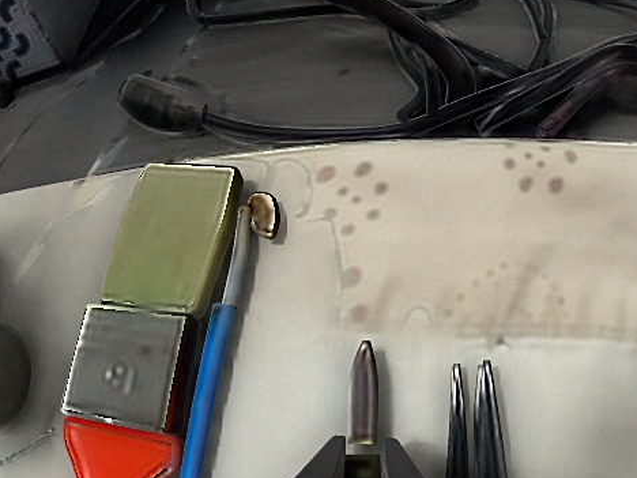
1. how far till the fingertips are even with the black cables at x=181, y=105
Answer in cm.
Estimated 7.3 cm.
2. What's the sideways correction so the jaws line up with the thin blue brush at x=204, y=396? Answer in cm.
4.3 cm left to line up with the thin blue brush at x=204, y=396.
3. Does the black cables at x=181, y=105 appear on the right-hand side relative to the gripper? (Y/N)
N.
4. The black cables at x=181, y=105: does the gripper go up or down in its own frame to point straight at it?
In the gripper's own frame, pointing straight at the black cables at x=181, y=105 requires the gripper to move up.
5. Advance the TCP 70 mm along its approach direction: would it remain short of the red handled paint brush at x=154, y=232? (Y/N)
N.
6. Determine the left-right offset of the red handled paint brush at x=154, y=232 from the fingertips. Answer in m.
Something like 0.065 m left.
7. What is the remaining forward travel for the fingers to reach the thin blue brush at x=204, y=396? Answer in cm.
Around 1.0 cm to go.
